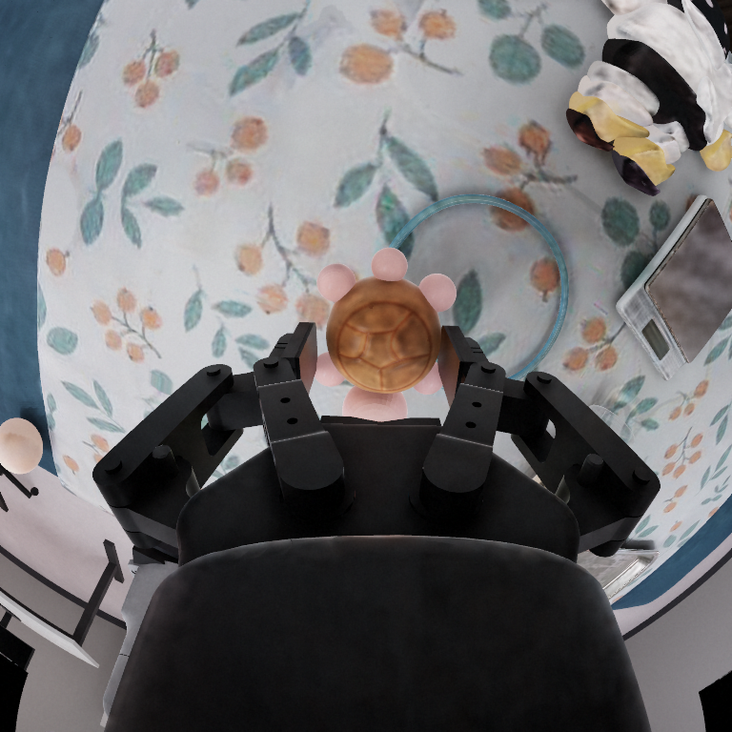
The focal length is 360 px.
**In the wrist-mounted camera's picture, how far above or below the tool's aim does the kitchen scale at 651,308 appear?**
Estimate: 0.6 centimeters up.

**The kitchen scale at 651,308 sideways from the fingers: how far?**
Should be 20.3 centimeters to the right.

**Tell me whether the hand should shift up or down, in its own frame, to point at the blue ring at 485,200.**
The gripper should go up.

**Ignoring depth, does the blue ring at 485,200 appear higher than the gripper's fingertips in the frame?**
Yes.

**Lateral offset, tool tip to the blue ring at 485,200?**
6.2 centimeters to the right.

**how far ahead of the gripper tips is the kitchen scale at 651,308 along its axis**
6.6 centimeters in the pointing direction.

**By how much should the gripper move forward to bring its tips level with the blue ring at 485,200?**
Looks like 7.1 centimeters.

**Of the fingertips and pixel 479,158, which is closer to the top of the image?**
Pixel 479,158 is closer to the top edge than the fingertips.

